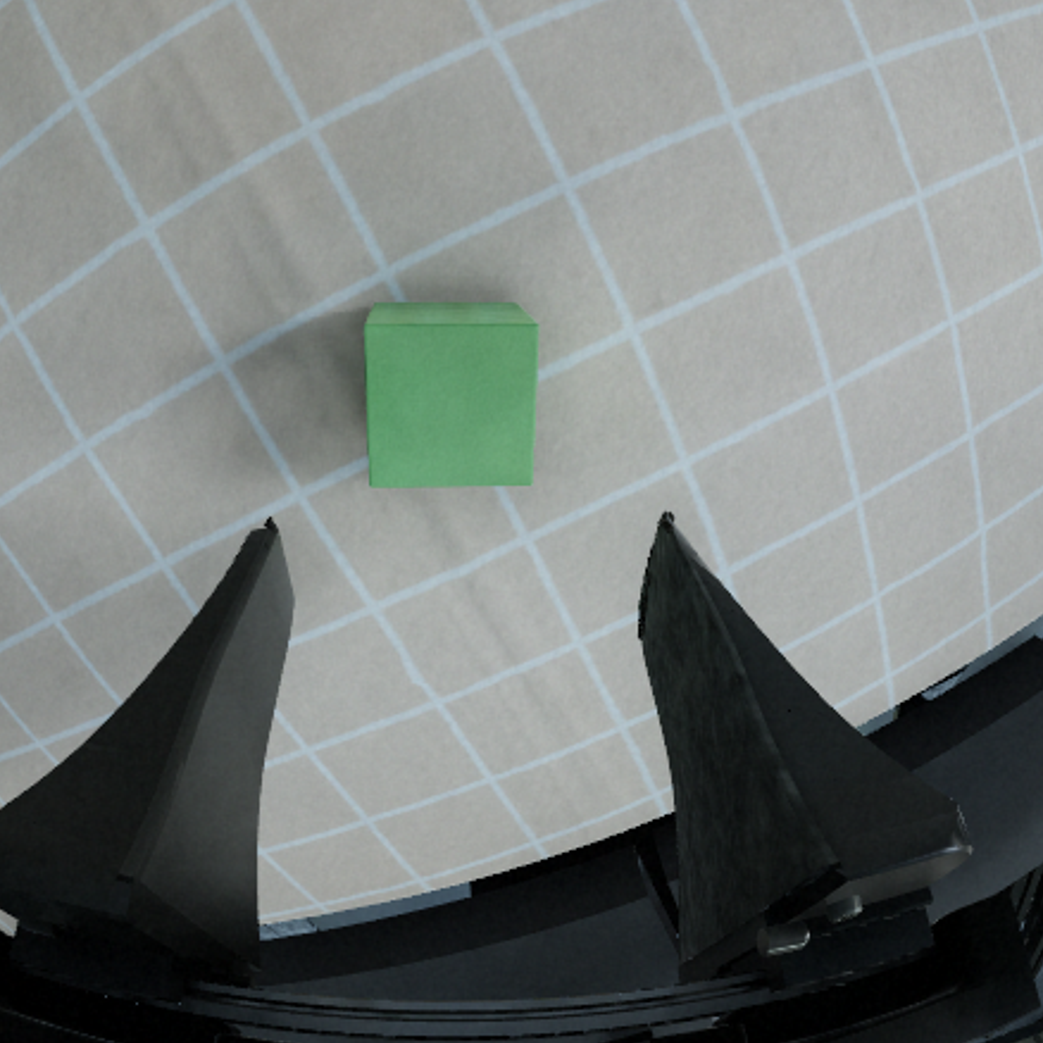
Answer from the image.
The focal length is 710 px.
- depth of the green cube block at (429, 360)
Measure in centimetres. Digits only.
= 13.7
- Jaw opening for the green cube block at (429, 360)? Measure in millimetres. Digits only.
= 34
